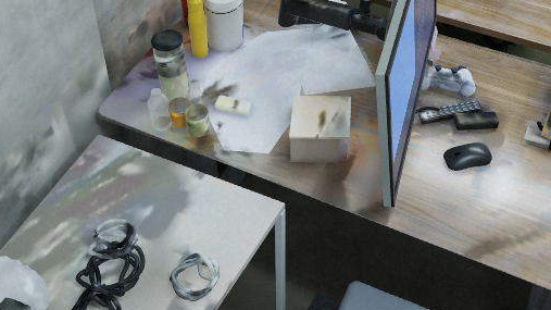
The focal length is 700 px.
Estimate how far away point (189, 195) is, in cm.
164.2
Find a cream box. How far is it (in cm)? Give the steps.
Position in the image: (330, 109)
Edges: (291, 117), (349, 117)
Apparent size = 349 − 291 = 58 px
Physical size ≈ 14.0 cm
Depth = focal length × physical size / apparent size = 700 × 14.0 / 58 = 169.0 cm
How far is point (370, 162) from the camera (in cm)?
170.5
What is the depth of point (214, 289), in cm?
147.1
